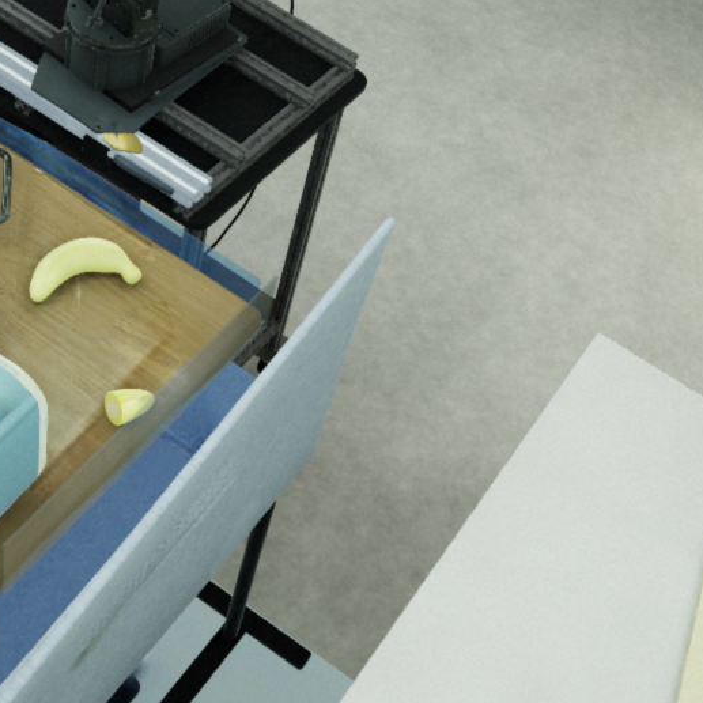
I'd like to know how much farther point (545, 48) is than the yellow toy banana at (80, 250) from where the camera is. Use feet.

I'd say 4.8 feet.

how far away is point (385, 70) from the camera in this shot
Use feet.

About 8.6 feet from the camera.

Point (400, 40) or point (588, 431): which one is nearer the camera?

Point (588, 431) is closer.

